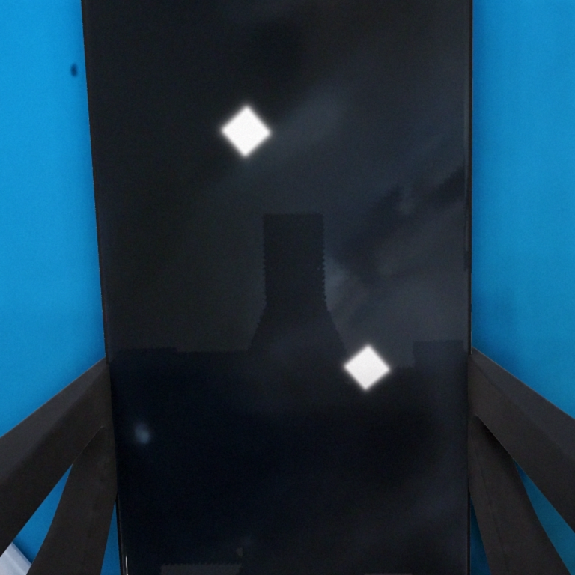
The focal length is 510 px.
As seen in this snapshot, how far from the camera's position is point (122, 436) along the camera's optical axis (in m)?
0.106

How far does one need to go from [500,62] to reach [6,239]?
0.117 m

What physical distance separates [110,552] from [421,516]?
0.243 feet

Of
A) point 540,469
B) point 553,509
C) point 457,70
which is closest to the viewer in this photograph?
point 540,469

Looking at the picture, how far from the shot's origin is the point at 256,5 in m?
0.097

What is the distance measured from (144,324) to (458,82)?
7.8cm

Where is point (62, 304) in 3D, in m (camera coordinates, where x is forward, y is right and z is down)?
(0.117, -0.052, 0.004)

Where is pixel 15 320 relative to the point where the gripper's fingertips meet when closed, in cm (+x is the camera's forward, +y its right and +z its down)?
(0.4, -6.3, -1.1)

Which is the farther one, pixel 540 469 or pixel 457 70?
pixel 457 70

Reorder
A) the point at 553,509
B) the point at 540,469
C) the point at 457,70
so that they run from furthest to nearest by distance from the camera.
1. the point at 553,509
2. the point at 457,70
3. the point at 540,469

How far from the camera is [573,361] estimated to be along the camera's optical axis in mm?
117

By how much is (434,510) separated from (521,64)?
0.320 ft

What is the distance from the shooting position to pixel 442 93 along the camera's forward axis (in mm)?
98

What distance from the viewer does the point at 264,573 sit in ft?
0.355

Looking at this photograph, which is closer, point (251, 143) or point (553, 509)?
point (251, 143)

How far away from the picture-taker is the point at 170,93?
0.323 feet

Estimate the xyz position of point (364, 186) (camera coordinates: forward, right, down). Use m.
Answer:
(0.100, 0.015, -0.020)

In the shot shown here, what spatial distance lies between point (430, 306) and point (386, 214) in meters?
0.020

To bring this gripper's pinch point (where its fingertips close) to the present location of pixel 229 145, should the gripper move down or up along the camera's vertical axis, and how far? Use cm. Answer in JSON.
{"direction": "up", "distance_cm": 4.6}

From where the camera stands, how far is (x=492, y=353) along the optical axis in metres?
0.117

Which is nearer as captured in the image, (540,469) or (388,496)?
(540,469)

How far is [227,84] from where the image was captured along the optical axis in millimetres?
98

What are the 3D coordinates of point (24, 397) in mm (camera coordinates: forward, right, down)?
(119, -62, 26)

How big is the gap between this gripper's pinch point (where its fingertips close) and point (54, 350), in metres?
0.054

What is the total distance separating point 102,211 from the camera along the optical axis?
101mm

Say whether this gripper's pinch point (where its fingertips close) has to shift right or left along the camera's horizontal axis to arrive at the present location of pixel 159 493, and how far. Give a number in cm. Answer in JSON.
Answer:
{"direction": "left", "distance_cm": 2.7}

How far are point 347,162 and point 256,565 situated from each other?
86mm
